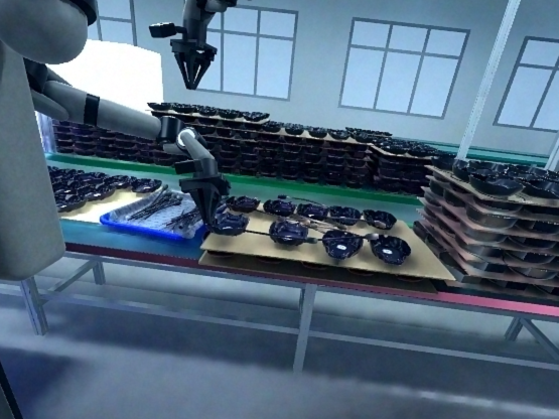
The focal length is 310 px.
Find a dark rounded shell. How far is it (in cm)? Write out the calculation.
Position in the image: (389, 255)
Opposite edges: (369, 246), (410, 253)
Size in the image = √((410 − 369)² + (253 − 246)²) = 42 px
Actual size ≈ 9.7 cm
Depth = focal length × actual size ÷ size in the image = 310 × 9.7 ÷ 42 = 71.6 cm
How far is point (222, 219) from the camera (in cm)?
75.1
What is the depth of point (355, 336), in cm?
132.0
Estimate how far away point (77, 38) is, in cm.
29.0
